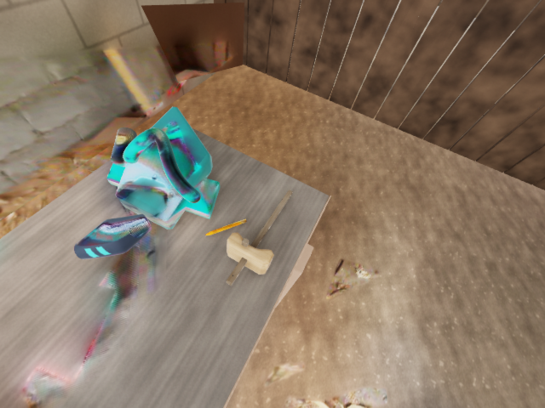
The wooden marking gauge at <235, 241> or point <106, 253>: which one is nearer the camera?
point <106, 253>
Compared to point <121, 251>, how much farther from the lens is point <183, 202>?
0.153m
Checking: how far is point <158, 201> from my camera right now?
0.490m
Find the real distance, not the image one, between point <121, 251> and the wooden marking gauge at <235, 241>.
0.191m
